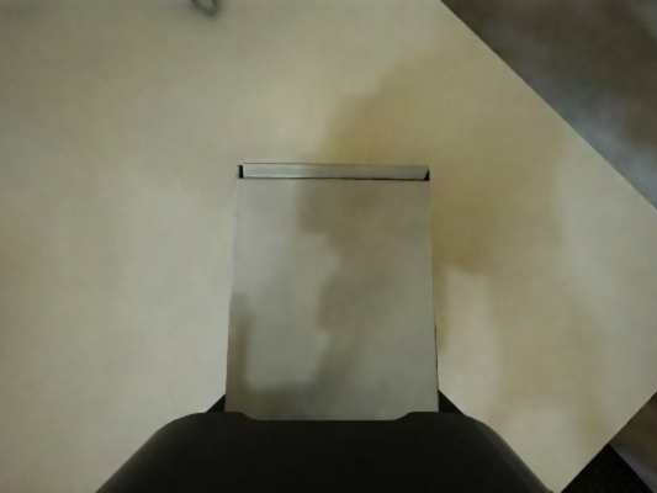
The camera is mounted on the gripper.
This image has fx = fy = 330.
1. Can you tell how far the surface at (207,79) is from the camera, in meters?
About 0.267 m.
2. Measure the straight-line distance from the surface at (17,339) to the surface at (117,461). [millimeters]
Close to 112 mm.
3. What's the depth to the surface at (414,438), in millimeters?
Looks like 34 mm.
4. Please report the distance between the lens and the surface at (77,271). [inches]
That's 9.6 in.
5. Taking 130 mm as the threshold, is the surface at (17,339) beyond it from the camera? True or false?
true
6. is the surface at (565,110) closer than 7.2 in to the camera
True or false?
false
